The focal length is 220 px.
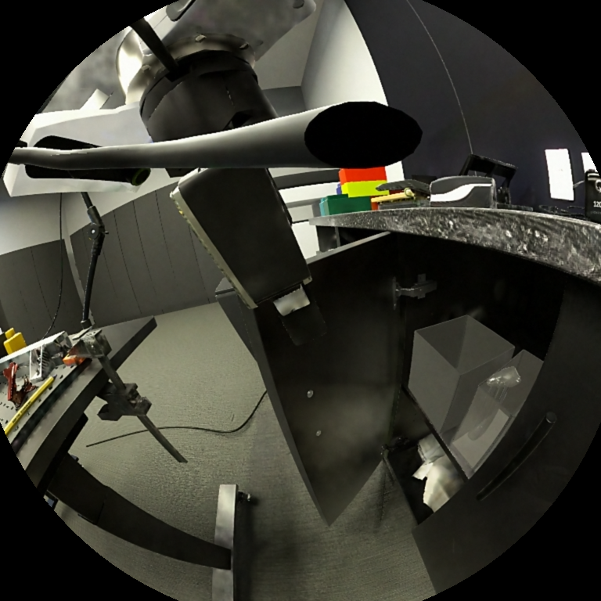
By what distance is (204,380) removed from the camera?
4.440 feet

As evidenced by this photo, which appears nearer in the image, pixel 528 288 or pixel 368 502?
pixel 528 288

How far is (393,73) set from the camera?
0.71 metres

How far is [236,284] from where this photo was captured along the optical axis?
0.09 meters

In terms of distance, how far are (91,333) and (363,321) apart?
347 mm

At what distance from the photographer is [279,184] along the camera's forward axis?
130.7cm

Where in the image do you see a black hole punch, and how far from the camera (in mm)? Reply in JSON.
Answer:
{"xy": [473, 165], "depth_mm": 359}

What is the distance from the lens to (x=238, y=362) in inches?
59.67

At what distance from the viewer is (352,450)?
0.36m

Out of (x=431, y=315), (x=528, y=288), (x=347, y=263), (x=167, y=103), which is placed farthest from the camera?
(x=528, y=288)

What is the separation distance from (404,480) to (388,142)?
0.81 meters

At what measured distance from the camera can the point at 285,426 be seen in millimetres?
212

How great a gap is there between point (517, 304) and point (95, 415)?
2.36 meters

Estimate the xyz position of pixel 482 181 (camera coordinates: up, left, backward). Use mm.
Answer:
(233, -357, -291)

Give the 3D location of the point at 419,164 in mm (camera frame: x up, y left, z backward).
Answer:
(721, -629, -916)

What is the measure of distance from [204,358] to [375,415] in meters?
1.55

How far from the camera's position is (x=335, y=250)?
0.24 meters

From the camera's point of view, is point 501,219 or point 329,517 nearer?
point 501,219
